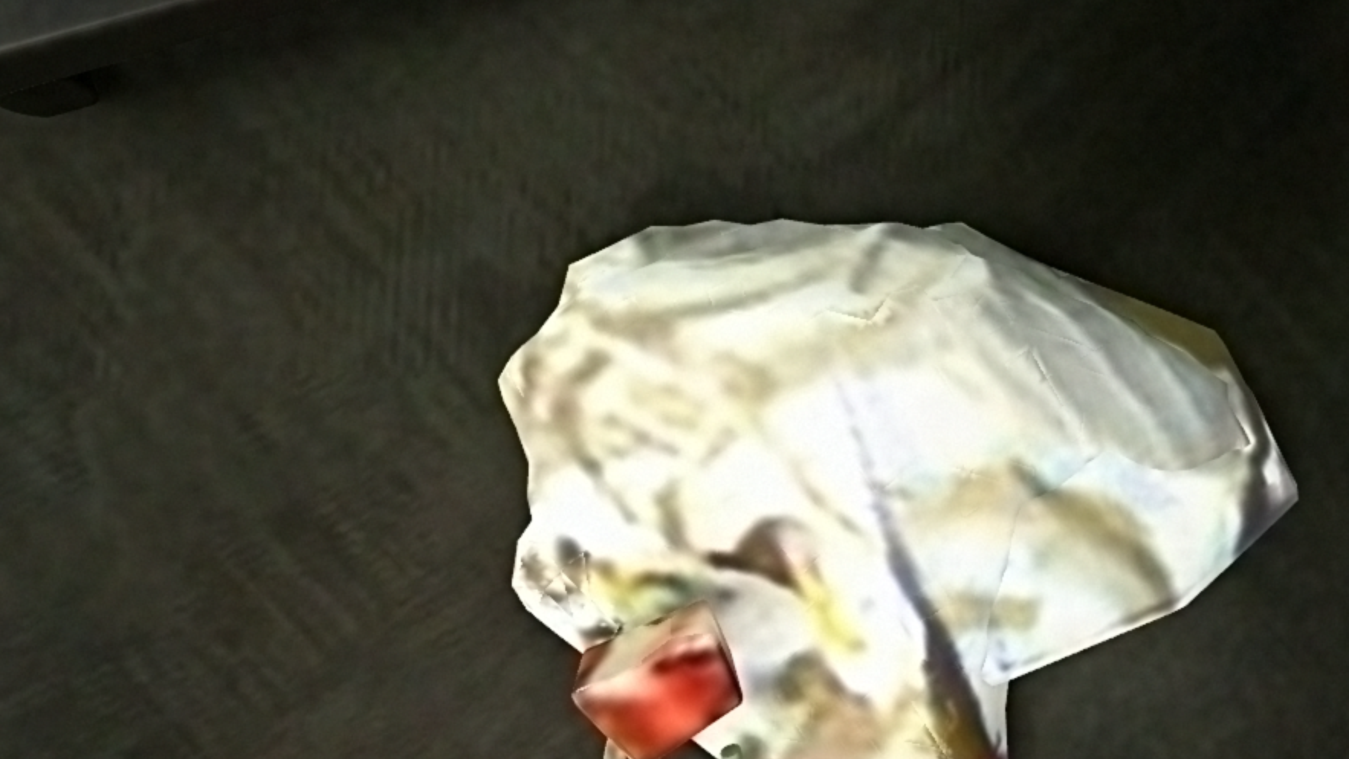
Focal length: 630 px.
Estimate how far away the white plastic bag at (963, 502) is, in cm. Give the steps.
Real span ≈ 44.3 cm
Opposite edges: (519, 537), (1292, 477)
Span in the image = √((1292 − 519)² + (537 − 477)²) = 775 px
Depth = focal length × real span / span in the image = 630 × 44.3 / 775 = 36.0 cm
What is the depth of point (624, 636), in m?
0.329
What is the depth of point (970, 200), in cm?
41.7
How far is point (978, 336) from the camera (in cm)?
31.9
